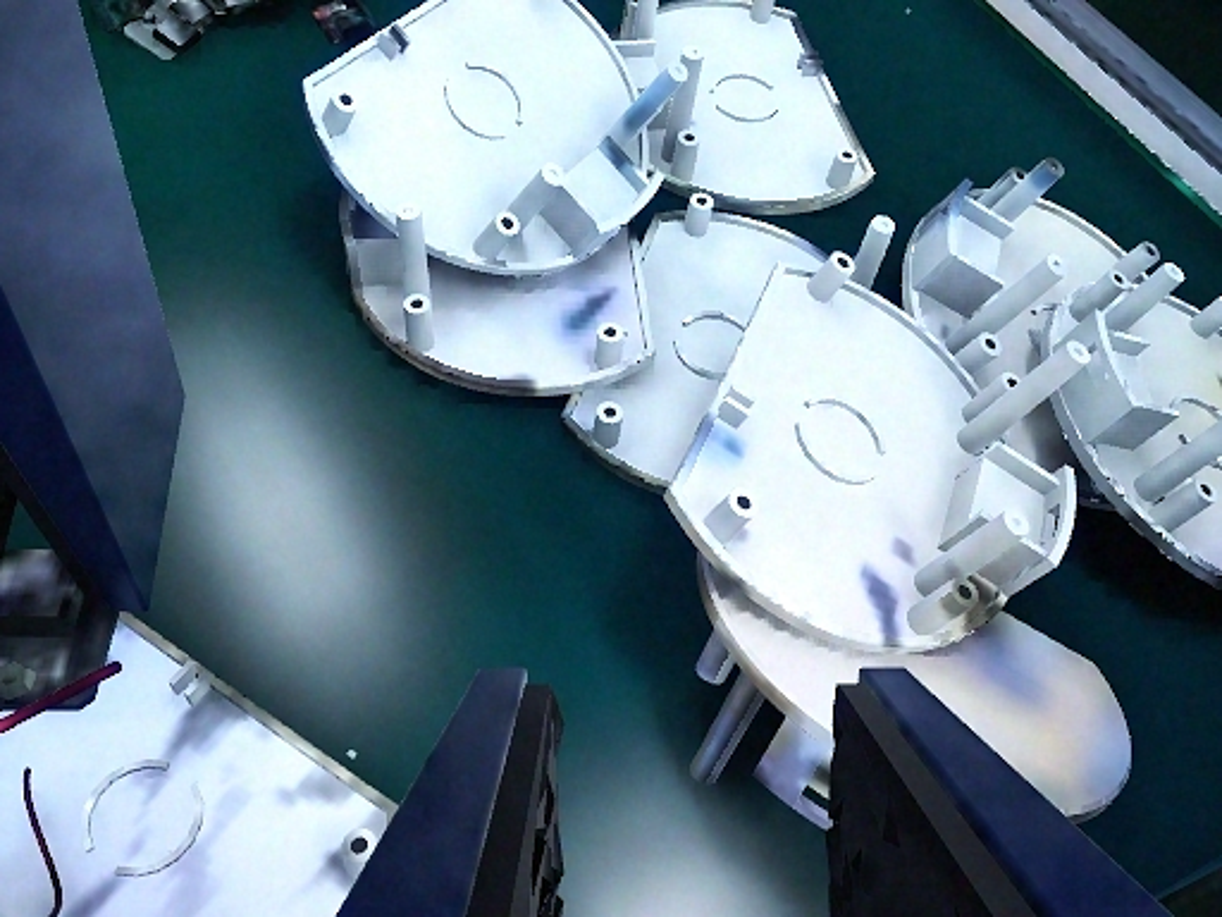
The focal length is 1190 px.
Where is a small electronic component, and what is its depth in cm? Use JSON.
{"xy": [332, 15], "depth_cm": 31.9}
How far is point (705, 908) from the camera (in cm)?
20.4
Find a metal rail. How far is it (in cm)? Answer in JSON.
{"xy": [1182, 137], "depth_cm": 34.7}
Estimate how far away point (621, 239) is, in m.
0.283
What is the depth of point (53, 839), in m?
0.196
